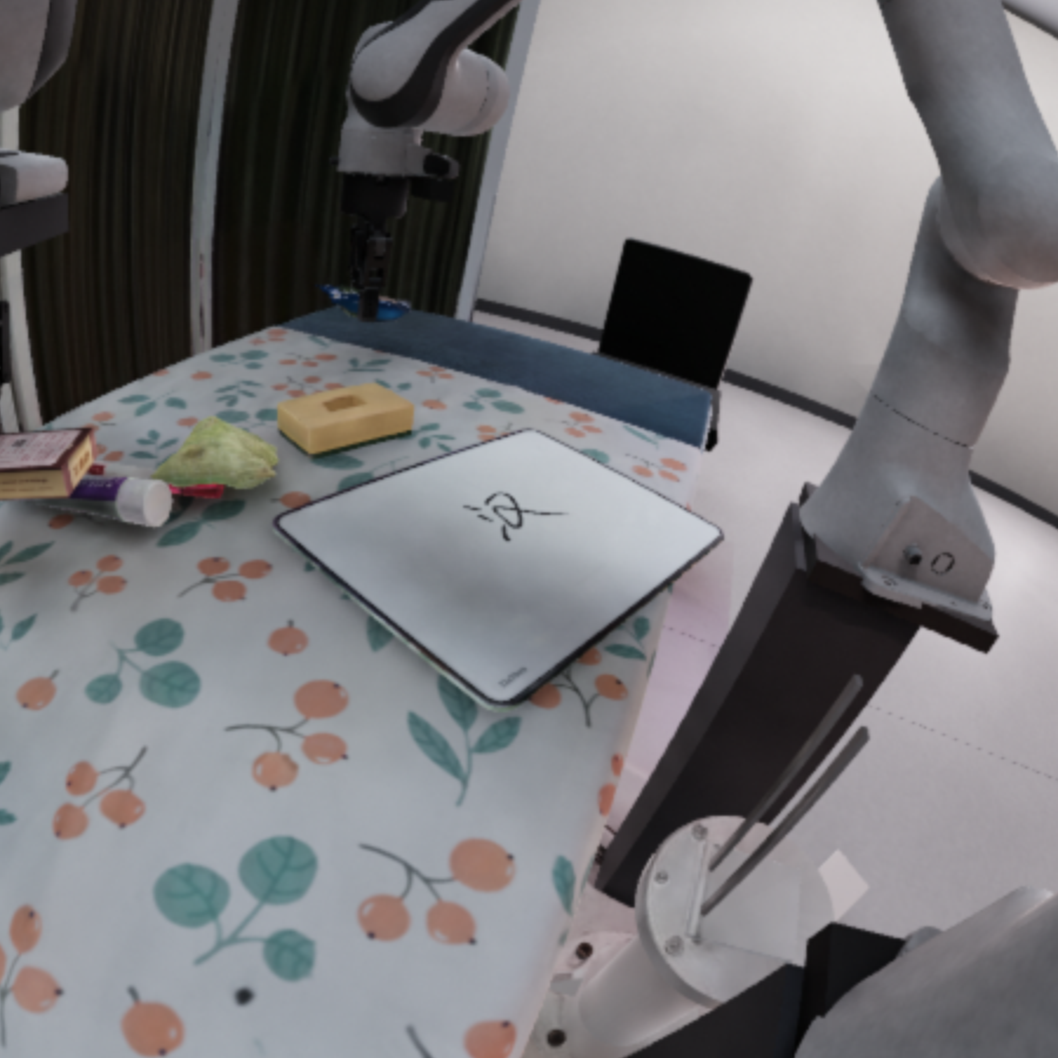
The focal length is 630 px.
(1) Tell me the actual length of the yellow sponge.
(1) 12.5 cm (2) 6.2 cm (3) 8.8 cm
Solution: 1
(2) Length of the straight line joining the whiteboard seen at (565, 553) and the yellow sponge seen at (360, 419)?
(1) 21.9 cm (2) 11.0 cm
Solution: 1
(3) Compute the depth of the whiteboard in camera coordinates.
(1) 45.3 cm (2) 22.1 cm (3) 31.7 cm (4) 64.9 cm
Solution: 1
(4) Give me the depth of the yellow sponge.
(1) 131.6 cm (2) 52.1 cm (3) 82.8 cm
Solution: 2
